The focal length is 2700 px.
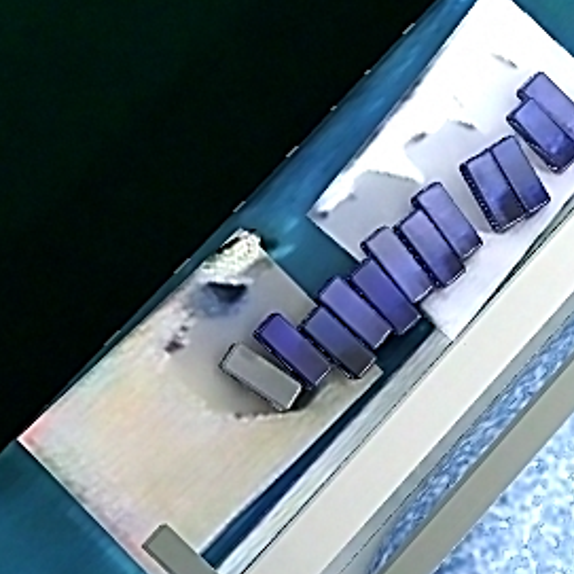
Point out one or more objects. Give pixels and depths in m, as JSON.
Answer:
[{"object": "purple-blue boxes", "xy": [284, 342], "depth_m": 4.685}]

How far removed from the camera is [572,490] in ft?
13.715

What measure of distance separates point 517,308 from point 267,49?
202.7 centimetres

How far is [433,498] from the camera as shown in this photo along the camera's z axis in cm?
421.6

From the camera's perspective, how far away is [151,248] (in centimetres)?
551.3

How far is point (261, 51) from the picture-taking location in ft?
18.383

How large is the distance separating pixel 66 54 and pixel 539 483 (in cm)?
176.4

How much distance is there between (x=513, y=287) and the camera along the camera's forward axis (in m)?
3.682

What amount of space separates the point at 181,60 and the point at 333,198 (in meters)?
0.904

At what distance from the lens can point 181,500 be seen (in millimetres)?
4664

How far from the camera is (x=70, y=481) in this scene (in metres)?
4.625

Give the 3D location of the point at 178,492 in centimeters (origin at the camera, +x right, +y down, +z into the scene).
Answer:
(-18.4, 35.1, 466.4)

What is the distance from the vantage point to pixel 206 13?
5.584 metres

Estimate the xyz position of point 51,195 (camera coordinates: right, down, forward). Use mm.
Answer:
(-474, -184, 5477)

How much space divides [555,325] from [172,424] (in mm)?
725
